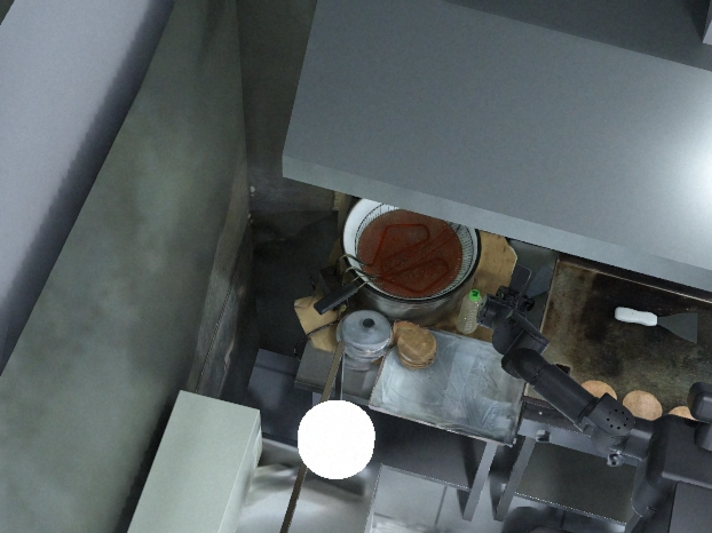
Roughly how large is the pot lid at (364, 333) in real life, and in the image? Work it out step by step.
Physical span ≈ 15.4 cm
Opposite edges: (340, 333), (392, 333)
Span in pixels = 392 - 340 = 52 px
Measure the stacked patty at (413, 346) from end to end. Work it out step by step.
Physical span ≈ 11.2 cm
Opposite edges: (400, 353), (433, 337)
Span in pixels = √((433 - 400)² + (353 - 337)²) = 37 px
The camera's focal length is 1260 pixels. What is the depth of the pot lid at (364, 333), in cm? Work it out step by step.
Distance from the camera = focal length · physical span / span in pixels = 1260 · 15.4 / 52 = 373.2 cm
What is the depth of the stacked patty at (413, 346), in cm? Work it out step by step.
Distance from the camera = focal length · physical span / span in pixels = 1260 · 11.2 / 37 = 381.4 cm
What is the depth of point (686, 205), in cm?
265.5
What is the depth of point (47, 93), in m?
2.161
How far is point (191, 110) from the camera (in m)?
2.888
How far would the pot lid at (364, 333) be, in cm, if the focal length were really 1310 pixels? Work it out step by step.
Distance from the camera = focal length · physical span / span in pixels = 1310 · 15.4 / 52 = 388.0 cm
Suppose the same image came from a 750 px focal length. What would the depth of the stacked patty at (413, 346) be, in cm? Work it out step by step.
Distance from the camera = focal length · physical span / span in pixels = 750 · 11.2 / 37 = 227.0 cm
